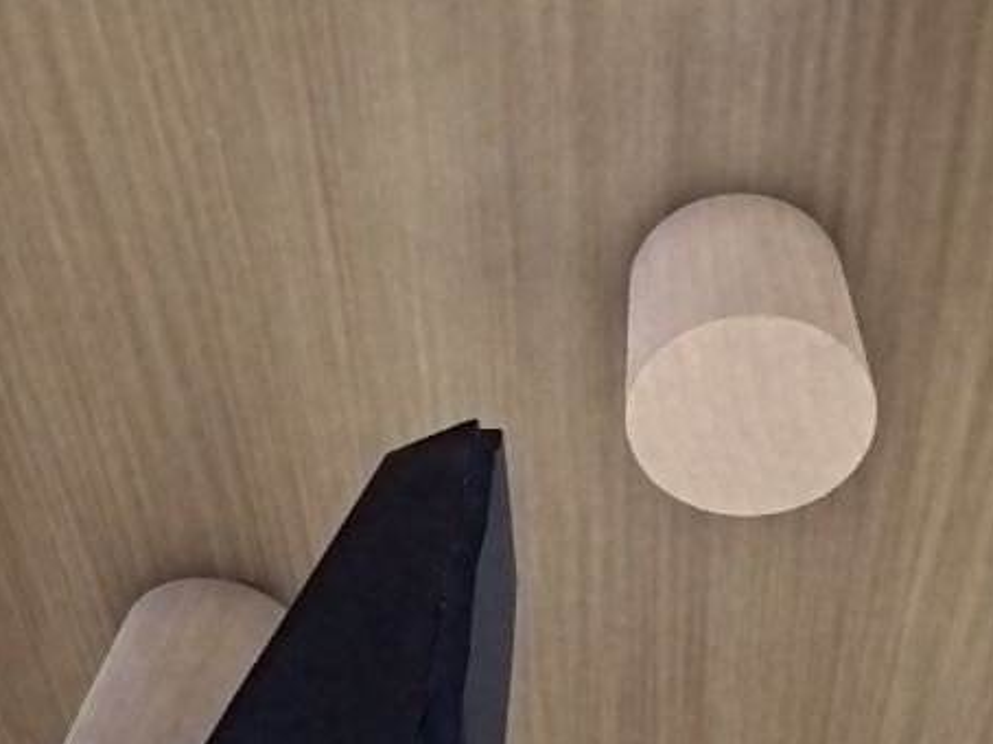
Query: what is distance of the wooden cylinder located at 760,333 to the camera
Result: 13.3 centimetres
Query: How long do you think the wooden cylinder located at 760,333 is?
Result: 4.0 centimetres
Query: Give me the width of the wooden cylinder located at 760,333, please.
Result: 2.7 centimetres
